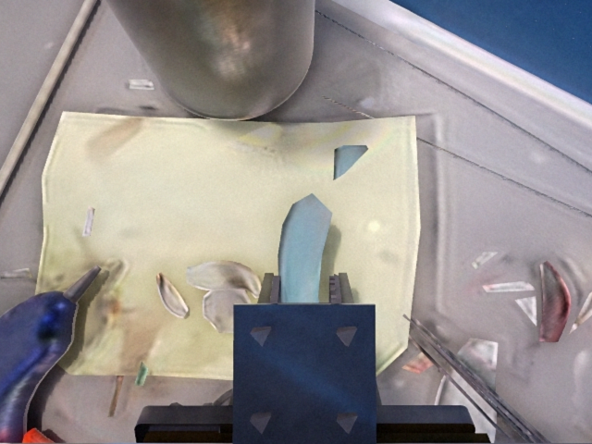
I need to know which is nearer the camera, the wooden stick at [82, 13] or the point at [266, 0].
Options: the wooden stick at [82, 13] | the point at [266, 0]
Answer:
the point at [266, 0]
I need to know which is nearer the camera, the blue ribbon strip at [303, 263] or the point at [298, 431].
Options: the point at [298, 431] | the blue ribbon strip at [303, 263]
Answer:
the point at [298, 431]
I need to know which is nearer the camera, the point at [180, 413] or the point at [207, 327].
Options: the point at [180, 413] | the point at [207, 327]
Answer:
the point at [180, 413]
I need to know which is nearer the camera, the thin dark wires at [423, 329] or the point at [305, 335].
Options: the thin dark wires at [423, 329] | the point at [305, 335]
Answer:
the point at [305, 335]
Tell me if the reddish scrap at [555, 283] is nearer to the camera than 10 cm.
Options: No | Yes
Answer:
No
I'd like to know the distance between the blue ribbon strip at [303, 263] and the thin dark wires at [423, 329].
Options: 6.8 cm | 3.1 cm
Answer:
6.8 cm
